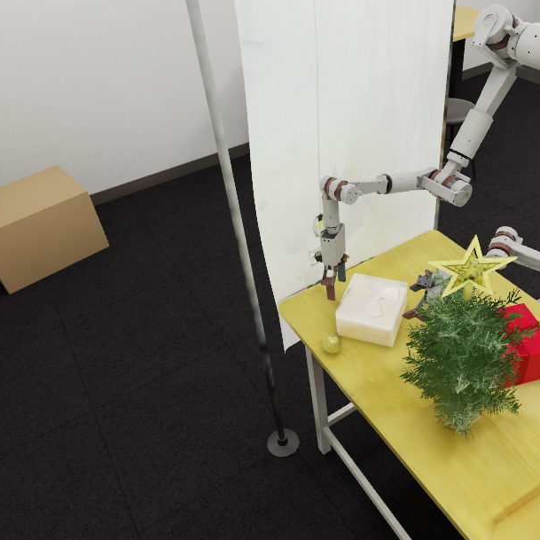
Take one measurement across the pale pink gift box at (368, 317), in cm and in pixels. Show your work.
Physical span ≈ 18.0 cm
Opposite edges: (364, 340), (377, 277)
Span in the image = sqrt((377 - 364)^2 + (340 - 277)^2) = 64 px
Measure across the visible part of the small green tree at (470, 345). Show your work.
Physical span ≈ 28.4 cm
Opposite edges: (446, 427), (485, 295)
Span in the image = sqrt((485 - 446)^2 + (427 - 295)^2) = 138 px
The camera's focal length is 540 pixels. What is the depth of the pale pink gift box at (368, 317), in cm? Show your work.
Distance from the camera = focal length * physical span / span in the image = 540 * 18.0 / 64 = 151.9 cm
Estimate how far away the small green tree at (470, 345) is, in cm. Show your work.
Distance from the camera = focal length * physical span / span in the image = 540 * 28.4 / 138 = 111.1 cm
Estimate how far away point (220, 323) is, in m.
2.562
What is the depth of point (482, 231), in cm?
298.4
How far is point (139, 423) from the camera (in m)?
2.156
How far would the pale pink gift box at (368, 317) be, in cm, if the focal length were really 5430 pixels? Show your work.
Distance from the camera = focal length * physical span / span in the image = 5430 * 18.0 / 64 = 1527.2 cm
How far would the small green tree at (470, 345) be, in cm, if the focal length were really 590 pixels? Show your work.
Distance from the camera = focal length * physical span / span in the image = 590 * 28.4 / 138 = 121.4 cm
